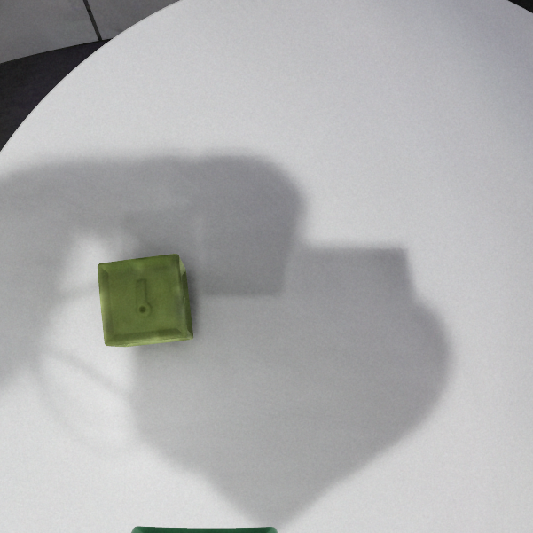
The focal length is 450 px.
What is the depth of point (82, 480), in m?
0.318
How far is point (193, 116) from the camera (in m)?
0.351
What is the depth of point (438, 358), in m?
0.326
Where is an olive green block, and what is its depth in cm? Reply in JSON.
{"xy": [158, 310], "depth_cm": 28.1}
